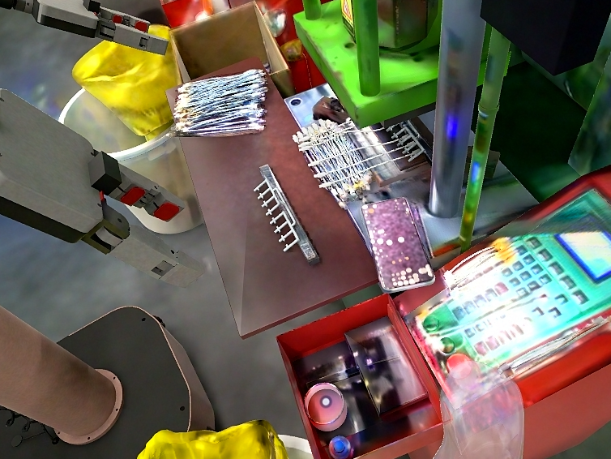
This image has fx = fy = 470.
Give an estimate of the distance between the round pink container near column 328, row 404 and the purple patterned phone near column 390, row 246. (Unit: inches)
10.0

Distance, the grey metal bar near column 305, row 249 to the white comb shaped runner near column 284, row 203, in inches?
3.7

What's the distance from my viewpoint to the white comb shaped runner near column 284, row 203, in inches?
31.0

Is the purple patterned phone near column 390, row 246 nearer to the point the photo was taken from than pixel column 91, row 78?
yes

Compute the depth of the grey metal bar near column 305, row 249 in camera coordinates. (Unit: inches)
29.2

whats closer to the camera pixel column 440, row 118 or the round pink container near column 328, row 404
pixel column 440, row 118

